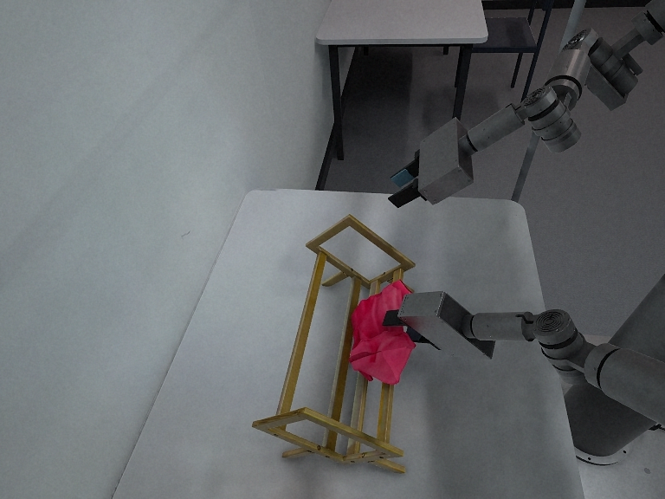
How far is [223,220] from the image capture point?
1.148 meters

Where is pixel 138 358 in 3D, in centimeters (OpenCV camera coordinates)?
(-37.3, 20.8, 80.4)

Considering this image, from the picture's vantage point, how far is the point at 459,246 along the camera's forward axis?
1.076m

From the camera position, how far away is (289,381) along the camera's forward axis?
0.730 m

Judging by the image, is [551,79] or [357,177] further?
[357,177]

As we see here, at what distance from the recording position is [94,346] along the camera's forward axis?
0.686 m

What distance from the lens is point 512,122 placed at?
0.670 meters

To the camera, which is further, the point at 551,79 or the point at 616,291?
the point at 616,291

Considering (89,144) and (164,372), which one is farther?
(164,372)

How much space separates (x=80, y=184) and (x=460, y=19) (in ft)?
6.584

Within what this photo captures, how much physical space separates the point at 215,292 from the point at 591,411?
2.940 feet

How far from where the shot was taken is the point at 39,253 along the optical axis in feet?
1.863

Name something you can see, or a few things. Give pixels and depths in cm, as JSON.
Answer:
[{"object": "towel", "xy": [387, 364], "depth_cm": 73.0}, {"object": "wooden rack", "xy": [275, 424], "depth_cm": 63.8}]

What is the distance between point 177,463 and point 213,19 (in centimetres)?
97.7

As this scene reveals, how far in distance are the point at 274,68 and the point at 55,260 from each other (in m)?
1.122

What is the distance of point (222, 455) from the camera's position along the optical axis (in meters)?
0.779

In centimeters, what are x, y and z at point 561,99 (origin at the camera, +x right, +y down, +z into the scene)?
(37.2, -24.4, 68.2)

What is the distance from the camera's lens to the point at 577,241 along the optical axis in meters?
2.016
